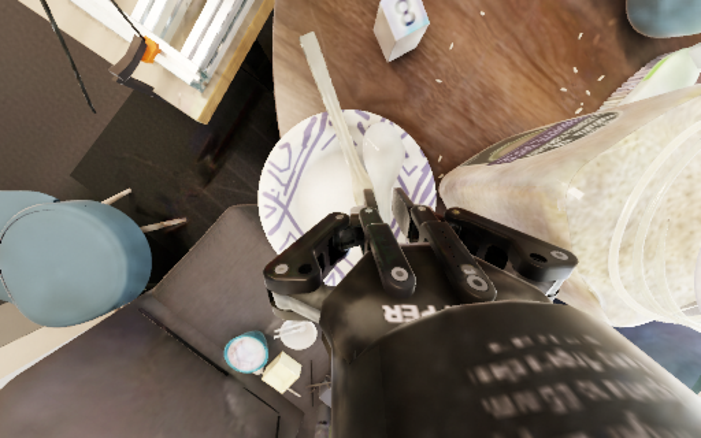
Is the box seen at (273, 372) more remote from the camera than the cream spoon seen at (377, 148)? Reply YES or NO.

YES

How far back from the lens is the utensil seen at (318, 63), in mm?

136 millimeters

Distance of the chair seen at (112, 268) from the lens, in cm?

82.8 centimeters

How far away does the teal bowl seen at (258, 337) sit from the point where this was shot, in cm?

89.5 centimeters

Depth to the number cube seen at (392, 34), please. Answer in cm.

16.0 centimeters

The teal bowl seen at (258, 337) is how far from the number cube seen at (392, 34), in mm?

1077 millimeters

